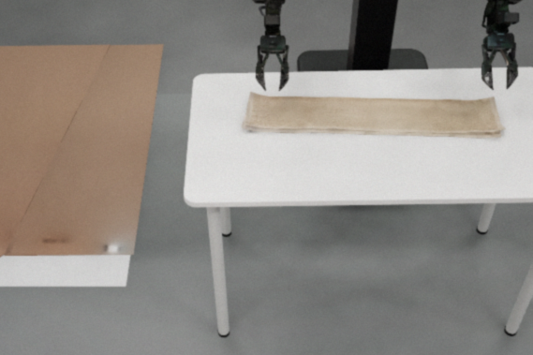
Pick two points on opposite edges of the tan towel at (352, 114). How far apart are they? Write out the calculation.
Physical span ≈ 78.8 cm
Opposite edges: (246, 112), (499, 117)
Apparent span = √((499 - 246)² + (117 - 112)²) = 253 px
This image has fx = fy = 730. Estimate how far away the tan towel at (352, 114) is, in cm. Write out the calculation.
Depth = focal length × physical span / apparent span = 730 × 78.8 / 253 = 227.4 cm
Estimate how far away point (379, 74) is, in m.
2.46
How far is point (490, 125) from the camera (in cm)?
224.8
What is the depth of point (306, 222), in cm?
302.9
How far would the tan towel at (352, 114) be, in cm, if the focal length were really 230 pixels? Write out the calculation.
Depth = focal length × physical span / apparent span = 230 × 78.8 / 253 = 71.6 cm
